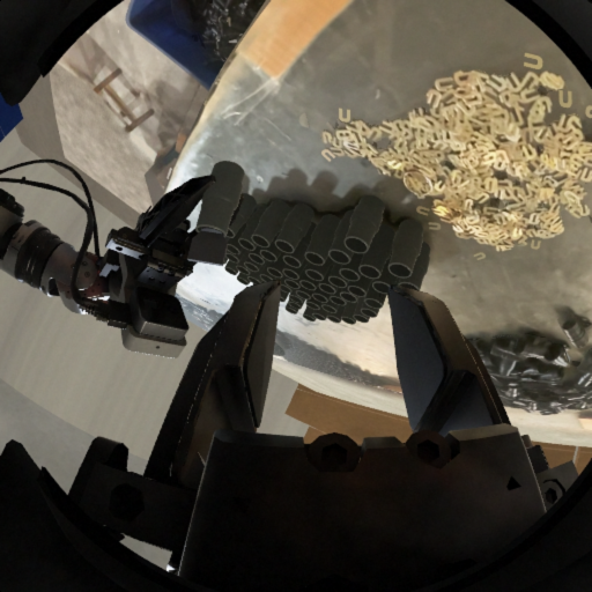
depth to the dark grey fitting located at (x=267, y=235):
28.2 cm
depth to the spot at (x=413, y=174):
18.7 cm
depth to the spot at (x=185, y=412):
5.2 cm
